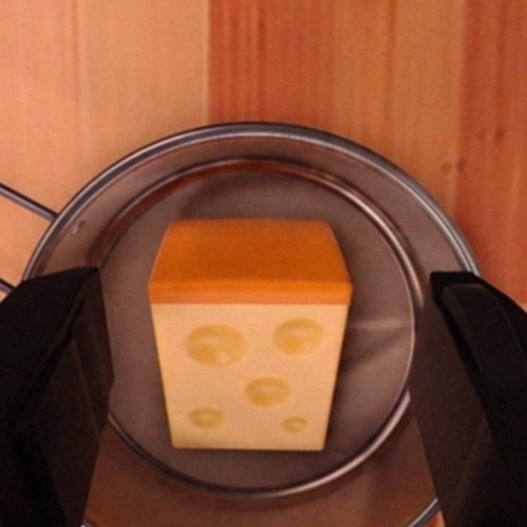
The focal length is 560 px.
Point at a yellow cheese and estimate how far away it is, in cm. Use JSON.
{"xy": [246, 335], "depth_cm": 11.2}
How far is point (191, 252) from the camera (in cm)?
11.3
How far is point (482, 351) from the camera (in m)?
0.068
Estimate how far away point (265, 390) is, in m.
0.126
